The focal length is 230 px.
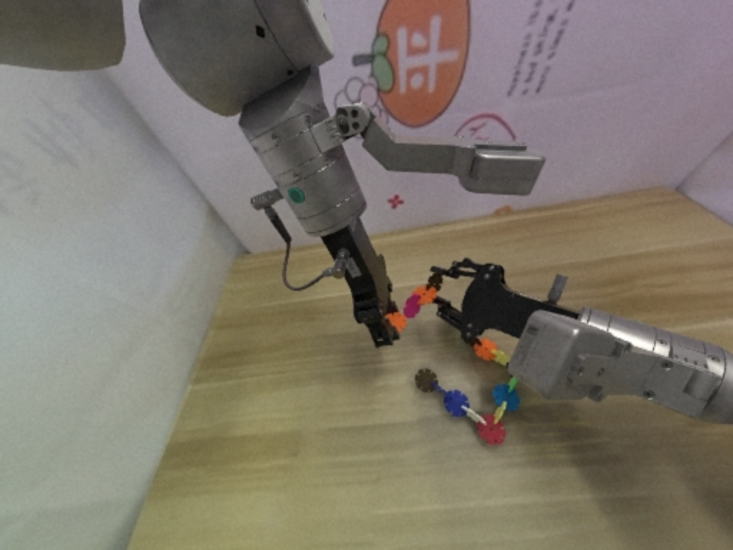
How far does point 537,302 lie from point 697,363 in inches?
3.74

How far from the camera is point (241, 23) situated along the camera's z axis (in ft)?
0.358

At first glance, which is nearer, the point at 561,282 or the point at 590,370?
the point at 590,370

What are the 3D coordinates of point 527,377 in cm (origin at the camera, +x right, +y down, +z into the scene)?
(8.7, 5.6, 12.7)

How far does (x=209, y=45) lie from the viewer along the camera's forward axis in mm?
115

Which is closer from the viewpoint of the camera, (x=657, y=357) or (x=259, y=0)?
(x=259, y=0)

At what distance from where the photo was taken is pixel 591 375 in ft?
0.400

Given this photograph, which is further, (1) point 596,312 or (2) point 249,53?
(1) point 596,312

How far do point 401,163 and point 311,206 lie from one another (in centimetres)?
6.8

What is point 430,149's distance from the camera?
0.146 metres

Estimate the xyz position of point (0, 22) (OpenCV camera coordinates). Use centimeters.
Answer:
(-10.3, -7.1, 6.6)

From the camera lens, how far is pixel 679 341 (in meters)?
0.170

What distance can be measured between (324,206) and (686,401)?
0.851 feet

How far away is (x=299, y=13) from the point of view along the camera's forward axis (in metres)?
0.107

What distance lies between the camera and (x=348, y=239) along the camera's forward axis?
0.187m

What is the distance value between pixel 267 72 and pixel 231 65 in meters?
0.017

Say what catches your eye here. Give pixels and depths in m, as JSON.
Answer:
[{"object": "blue snowflake block", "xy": [461, 398], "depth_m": 0.314}, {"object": "red snowflake block", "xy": [501, 431], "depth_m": 0.287}]

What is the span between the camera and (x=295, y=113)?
135mm
